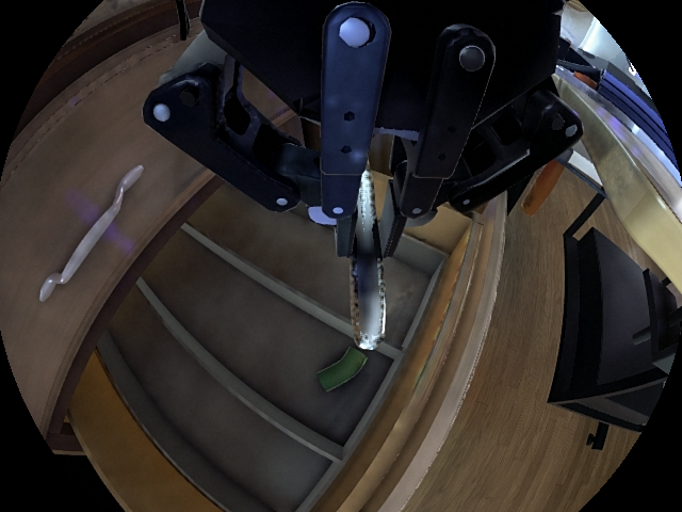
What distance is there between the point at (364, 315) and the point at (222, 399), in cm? 22.3 cm.
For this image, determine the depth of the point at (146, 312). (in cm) 26.5 cm.
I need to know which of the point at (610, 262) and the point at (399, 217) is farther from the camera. The point at (610, 262).
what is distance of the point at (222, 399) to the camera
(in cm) 21.2 cm.
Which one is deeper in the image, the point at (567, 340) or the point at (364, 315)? The point at (567, 340).
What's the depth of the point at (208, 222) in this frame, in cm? 34.5 cm.
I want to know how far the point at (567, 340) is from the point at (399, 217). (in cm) 61.6 cm.
